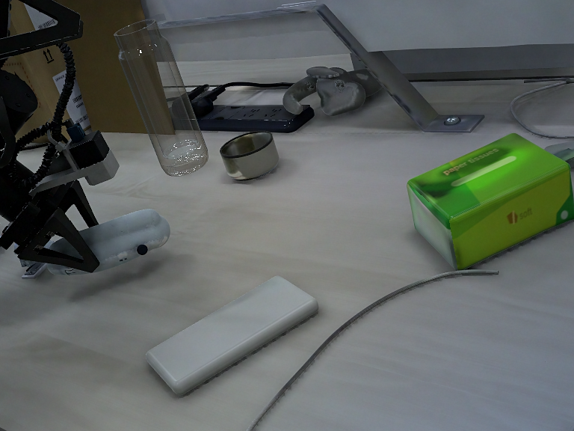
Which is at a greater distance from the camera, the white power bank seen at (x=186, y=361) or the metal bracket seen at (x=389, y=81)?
The metal bracket
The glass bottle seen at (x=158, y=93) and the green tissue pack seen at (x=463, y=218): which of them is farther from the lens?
The glass bottle
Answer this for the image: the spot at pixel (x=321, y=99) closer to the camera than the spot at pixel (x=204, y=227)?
No
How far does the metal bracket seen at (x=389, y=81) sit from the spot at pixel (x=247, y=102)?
35.1 centimeters
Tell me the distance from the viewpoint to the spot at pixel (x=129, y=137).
131.3 centimeters
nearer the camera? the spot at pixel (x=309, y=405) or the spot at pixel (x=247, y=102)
The spot at pixel (x=309, y=405)
